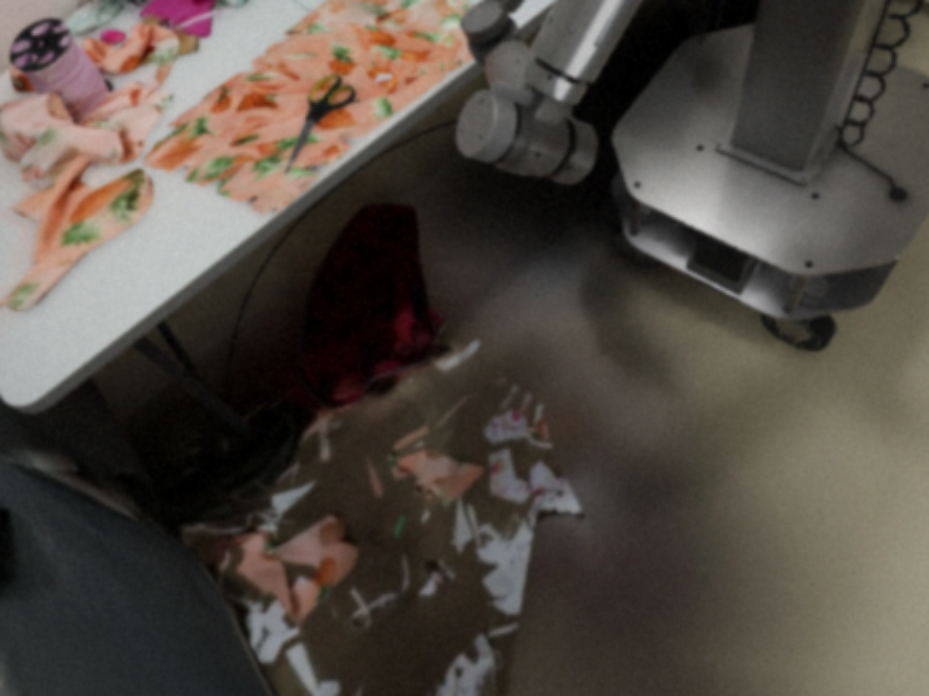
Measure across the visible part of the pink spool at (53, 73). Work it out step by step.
Physical span ≈ 10.8 cm
Endpoints: (35, 90), (81, 48)
Span in the image = √((81 - 35)² + (90 - 48)²) = 62 px
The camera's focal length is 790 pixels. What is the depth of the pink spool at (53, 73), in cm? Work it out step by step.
Depth = focal length · physical span / span in the image = 790 · 10.8 / 62 = 137.6 cm
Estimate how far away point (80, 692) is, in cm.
94.5
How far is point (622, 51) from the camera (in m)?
2.222
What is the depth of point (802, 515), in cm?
152.3
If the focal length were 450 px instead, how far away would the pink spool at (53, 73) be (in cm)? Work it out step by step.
Depth = focal length · physical span / span in the image = 450 · 10.8 / 62 = 78.4 cm
